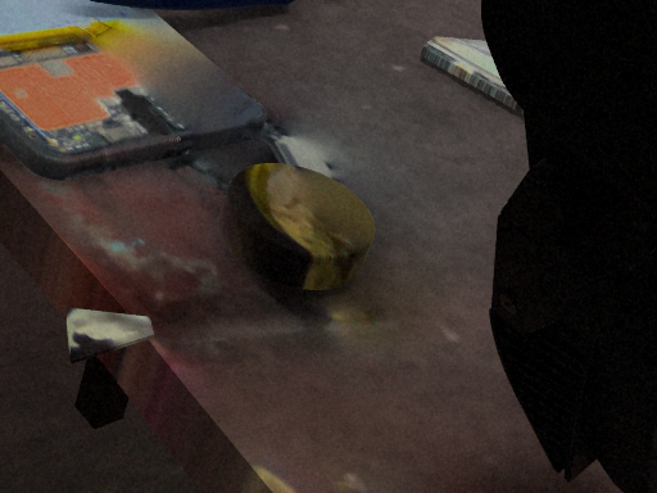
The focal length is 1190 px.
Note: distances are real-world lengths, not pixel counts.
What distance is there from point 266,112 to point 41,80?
0.204ft

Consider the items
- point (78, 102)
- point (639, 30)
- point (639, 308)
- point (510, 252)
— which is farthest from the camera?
point (78, 102)

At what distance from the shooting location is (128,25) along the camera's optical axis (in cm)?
34.9

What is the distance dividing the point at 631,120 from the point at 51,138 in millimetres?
189

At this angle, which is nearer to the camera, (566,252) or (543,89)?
(543,89)

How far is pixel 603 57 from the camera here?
13.0 centimetres

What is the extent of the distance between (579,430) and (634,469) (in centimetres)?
1.5

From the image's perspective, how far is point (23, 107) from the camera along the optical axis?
0.976ft

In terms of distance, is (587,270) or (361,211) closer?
(587,270)

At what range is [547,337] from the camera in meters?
0.216

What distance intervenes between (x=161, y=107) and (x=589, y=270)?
0.536ft

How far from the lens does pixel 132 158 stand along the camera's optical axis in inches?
11.83

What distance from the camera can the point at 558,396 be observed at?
0.225 m

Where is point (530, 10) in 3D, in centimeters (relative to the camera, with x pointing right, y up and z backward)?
(2.3, 2.7, -13.5)

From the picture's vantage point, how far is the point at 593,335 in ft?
0.655

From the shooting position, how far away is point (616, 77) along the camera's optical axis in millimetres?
130

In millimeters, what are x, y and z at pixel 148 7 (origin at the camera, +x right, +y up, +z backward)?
(-54, 71, -354)
